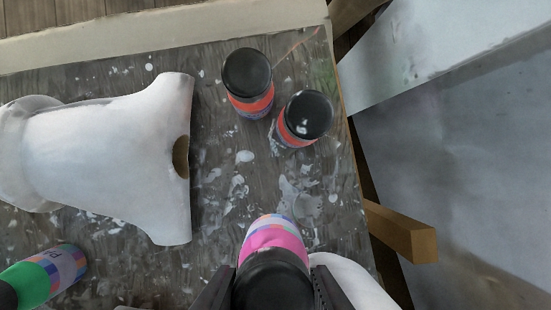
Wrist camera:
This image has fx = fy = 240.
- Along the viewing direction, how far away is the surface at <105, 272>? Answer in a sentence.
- Along the camera's viewing axis, the surface at <105, 272> is 0.241 meters out.
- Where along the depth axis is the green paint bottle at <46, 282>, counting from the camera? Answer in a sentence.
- The picture puts the green paint bottle at <46, 282> at a depth of 0.196 meters.
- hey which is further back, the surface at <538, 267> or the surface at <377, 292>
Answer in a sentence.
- Seen from the camera, of the surface at <538, 267> and the surface at <377, 292> the further one is the surface at <538, 267>.
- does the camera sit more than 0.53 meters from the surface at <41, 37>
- No.
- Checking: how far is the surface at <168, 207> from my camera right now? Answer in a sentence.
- Along the camera's viewing axis, the surface at <168, 207> is 0.193 meters out.
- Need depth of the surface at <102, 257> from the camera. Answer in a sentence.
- By my estimate, the surface at <102, 257> is 0.241 meters from the camera.
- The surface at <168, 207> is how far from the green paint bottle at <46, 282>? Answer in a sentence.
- The Euclidean distance from the green paint bottle at <46, 282> to the surface at <168, 207> measures 0.117 meters.
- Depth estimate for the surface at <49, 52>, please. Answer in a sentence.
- From the lens, the surface at <49, 52> is about 0.275 meters away.
